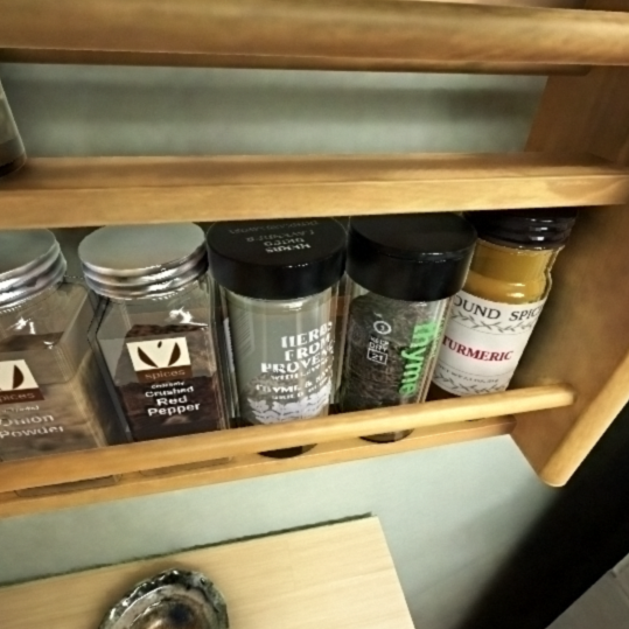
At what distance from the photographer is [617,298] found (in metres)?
0.150

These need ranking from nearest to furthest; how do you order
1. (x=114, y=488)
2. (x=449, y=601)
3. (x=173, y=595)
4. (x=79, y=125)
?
(x=79, y=125) → (x=114, y=488) → (x=173, y=595) → (x=449, y=601)

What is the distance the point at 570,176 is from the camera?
5.12 inches

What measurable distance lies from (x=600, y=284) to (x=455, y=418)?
77 millimetres

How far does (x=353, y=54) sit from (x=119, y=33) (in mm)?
42

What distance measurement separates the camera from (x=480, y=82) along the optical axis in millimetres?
170

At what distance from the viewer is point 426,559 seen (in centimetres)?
49.1

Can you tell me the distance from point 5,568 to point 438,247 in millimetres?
404

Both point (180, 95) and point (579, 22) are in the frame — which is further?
point (180, 95)

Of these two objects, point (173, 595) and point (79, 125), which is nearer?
point (79, 125)

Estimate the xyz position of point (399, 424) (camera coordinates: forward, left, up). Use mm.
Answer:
(158, -33, -43)

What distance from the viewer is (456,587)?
1.909 ft

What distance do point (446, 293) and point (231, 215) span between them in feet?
0.265

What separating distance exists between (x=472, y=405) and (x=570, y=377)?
0.165 feet

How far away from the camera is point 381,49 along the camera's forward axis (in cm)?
7.8

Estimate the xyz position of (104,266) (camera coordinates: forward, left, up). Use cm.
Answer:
(12.0, 6.3, 1.4)

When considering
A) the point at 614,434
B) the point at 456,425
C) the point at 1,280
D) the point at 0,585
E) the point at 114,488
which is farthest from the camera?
the point at 614,434

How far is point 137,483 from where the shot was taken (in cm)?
17.7

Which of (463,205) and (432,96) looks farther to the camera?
(432,96)

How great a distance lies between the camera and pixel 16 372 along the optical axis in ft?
0.425

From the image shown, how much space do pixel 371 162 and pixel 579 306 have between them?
4.30 inches

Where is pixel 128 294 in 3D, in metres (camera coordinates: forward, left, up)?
(0.125, 0.058, 0.006)

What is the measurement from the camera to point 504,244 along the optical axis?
0.152 meters
